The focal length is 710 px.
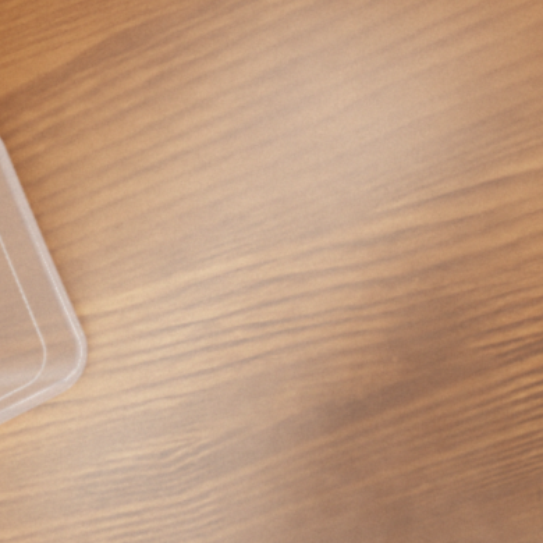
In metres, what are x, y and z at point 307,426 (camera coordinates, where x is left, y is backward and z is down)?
(-0.015, -0.313, 0.066)

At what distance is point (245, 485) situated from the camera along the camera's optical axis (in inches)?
12.31

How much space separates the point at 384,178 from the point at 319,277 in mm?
52

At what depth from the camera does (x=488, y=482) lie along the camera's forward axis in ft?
1.01

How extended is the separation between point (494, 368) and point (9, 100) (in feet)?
0.82

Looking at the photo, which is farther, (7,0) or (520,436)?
(7,0)

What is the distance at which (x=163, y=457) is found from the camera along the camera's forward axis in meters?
0.32

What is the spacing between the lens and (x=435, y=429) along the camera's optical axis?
0.31 metres

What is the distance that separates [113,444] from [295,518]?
0.278 ft

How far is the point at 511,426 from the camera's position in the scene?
0.31m

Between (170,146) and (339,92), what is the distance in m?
0.08

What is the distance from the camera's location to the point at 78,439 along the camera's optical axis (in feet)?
1.04

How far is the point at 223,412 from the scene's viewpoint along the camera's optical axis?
0.32 metres

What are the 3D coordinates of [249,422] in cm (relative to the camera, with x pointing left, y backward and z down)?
(1.0, -31.4, 6.5)

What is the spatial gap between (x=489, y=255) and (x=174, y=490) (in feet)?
0.55

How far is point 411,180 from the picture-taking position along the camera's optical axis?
1.039ft

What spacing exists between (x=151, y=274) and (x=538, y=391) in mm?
170

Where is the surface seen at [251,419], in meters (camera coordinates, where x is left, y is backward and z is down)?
(0.009, -0.314, 0.064)

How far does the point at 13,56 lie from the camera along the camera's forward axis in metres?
0.33
